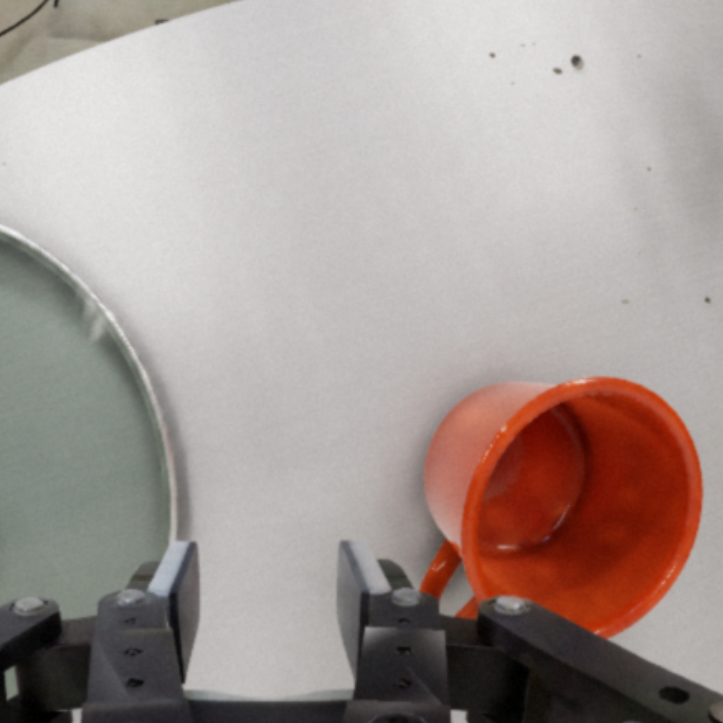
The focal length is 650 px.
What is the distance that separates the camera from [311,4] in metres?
0.256

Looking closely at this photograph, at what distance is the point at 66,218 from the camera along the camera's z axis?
244mm

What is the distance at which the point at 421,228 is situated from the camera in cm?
26.6

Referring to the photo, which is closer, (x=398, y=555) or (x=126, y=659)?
(x=126, y=659)

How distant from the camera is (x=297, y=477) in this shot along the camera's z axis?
0.262m

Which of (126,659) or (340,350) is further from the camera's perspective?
(340,350)

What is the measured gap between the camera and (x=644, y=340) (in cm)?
28.4

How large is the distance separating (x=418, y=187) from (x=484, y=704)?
0.210 m

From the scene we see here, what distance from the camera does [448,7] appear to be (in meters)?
0.265

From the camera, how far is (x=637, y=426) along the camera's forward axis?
0.222 m

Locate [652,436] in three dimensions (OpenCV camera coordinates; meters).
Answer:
(0.106, 0.025, 0.216)

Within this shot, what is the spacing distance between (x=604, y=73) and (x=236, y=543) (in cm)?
27.6

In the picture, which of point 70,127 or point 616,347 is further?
point 616,347

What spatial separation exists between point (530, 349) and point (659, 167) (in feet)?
0.375

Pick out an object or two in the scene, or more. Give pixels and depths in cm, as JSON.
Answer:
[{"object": "red cup", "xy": [550, 486], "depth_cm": 27.5}]

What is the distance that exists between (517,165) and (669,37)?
12.5 centimetres

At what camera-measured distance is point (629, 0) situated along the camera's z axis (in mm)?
279

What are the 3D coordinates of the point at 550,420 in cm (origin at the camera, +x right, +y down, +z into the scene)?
(8.3, 2.4, 27.5)
